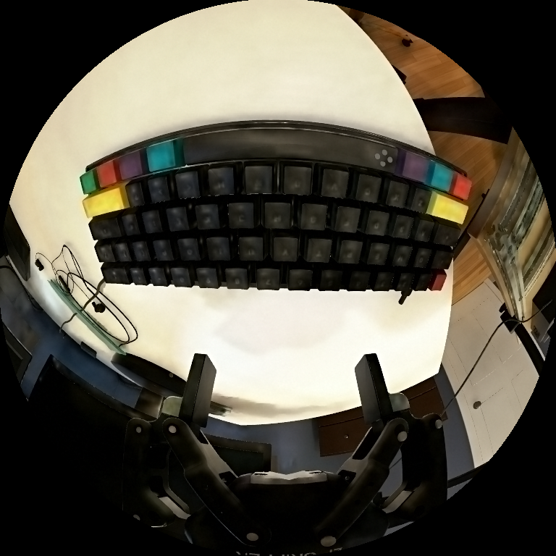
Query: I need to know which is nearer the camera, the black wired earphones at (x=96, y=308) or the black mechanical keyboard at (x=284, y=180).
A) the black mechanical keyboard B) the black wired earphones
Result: A
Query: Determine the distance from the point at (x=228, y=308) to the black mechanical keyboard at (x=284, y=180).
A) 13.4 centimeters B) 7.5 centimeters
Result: A
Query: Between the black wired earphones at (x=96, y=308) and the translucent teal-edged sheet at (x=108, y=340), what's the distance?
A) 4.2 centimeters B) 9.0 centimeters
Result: B
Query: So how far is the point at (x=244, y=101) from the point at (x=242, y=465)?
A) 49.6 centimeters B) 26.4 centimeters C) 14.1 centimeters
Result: A
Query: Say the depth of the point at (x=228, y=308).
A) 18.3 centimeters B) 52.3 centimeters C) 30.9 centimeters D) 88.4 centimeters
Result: A
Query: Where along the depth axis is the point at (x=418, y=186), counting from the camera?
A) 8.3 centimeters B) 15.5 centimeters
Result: A
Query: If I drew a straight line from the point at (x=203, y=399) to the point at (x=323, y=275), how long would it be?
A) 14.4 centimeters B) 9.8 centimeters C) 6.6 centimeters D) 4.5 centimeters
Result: B
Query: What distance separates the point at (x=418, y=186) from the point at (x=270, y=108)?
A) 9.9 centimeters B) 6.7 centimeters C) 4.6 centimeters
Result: A
